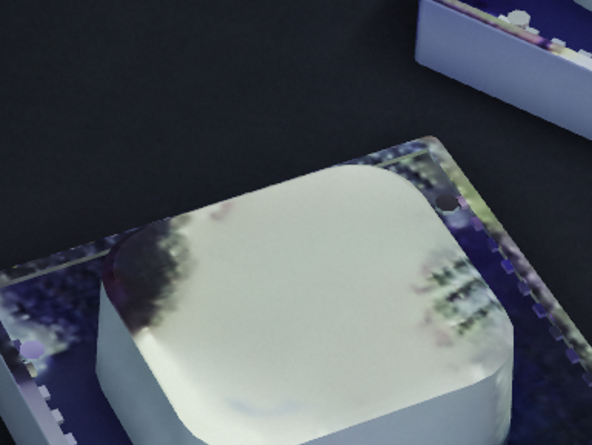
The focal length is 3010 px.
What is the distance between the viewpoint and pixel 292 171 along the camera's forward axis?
53.2 centimetres

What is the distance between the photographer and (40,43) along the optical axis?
0.553m

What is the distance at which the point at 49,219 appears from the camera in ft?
1.711

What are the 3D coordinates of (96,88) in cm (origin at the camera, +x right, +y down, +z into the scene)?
(-3.6, -2.4, 54.5)

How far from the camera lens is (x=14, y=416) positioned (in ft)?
1.574

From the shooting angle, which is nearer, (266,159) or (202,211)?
(202,211)

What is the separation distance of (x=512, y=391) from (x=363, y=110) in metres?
0.085

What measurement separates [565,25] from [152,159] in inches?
3.04

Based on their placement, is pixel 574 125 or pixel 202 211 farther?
pixel 574 125

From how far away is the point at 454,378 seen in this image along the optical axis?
0.448 metres

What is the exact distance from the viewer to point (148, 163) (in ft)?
1.745

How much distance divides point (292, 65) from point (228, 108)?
1.7 cm

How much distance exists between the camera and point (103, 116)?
21.27 inches

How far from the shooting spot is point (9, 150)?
0.533 meters

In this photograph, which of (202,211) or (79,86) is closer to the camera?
(202,211)

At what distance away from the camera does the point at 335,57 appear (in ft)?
1.815

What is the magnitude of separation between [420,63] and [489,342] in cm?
10.9

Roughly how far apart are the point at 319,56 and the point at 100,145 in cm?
4.6

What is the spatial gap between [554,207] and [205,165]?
0.062m

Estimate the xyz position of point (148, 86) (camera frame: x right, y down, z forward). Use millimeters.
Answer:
(-27, -25, 546)

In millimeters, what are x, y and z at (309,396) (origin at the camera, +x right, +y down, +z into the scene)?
(2, 26, 444)
